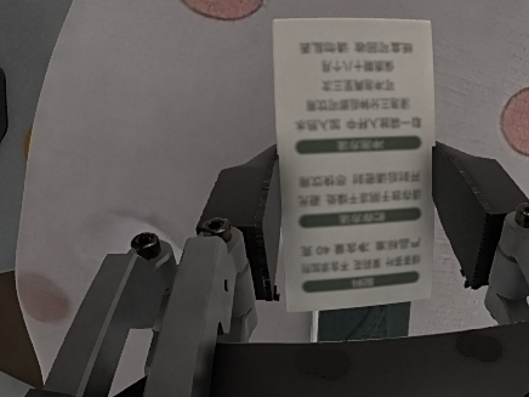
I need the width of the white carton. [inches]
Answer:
1.8
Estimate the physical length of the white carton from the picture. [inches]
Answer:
3.4
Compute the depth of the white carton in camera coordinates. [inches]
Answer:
4.5
